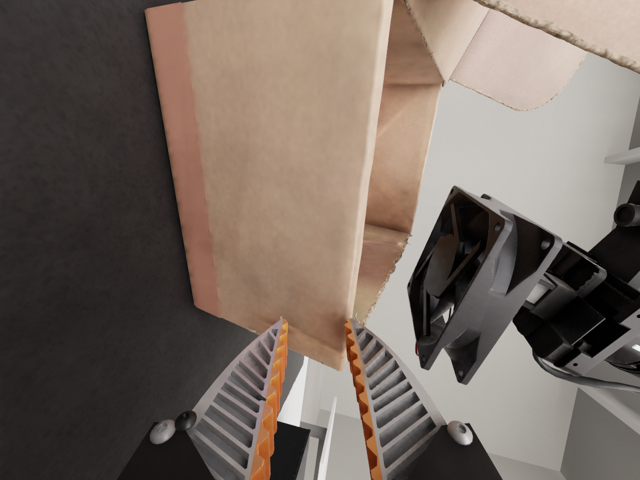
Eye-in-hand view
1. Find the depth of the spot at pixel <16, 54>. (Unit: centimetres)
About 6.2 centimetres.
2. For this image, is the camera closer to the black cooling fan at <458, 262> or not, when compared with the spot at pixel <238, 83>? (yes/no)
No.
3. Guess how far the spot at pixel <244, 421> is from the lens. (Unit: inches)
About 2.4 inches.
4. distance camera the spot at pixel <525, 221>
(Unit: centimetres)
About 13.0 centimetres.
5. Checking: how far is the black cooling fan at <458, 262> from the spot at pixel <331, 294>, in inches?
About 3.7 inches.
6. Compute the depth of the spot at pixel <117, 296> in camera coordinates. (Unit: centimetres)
About 9.7 centimetres.
